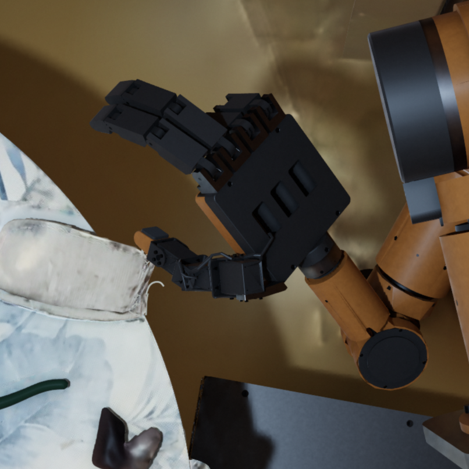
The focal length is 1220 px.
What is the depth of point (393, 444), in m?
1.730
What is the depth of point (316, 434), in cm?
172.5
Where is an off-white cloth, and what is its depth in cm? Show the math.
Pixel: (28, 268)
Edges: (62, 318), (89, 232)
Size in the image = sqrt((89 - 62)**2 + (318 - 232)**2) = 90 px
True size ~ 9.9 cm
Depth = focal length * true size / size in the image = 1220 * 9.9 / 90 = 134.2 cm
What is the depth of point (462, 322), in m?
0.939
